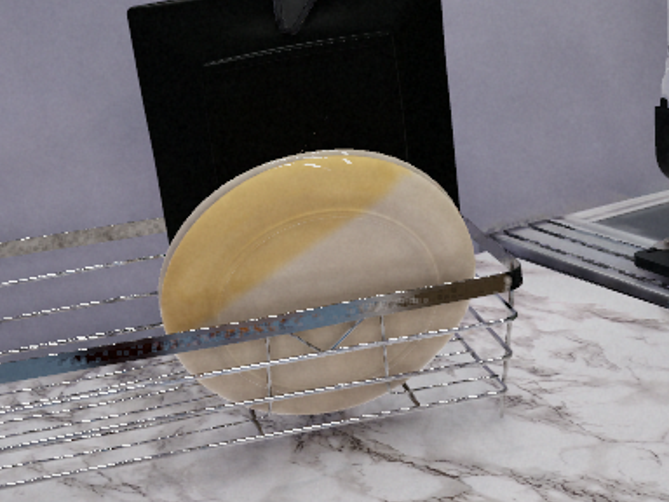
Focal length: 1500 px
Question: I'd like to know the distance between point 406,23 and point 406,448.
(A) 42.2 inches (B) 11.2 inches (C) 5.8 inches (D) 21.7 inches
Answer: B

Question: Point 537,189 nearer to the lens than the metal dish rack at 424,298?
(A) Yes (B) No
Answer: B

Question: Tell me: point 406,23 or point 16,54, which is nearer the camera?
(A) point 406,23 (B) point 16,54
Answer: A

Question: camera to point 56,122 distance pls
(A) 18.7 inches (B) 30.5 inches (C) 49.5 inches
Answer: C

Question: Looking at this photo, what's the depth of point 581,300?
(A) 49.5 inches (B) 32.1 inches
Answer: A

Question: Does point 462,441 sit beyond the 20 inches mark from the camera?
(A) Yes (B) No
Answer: A

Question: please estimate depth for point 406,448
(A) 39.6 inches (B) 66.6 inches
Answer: A

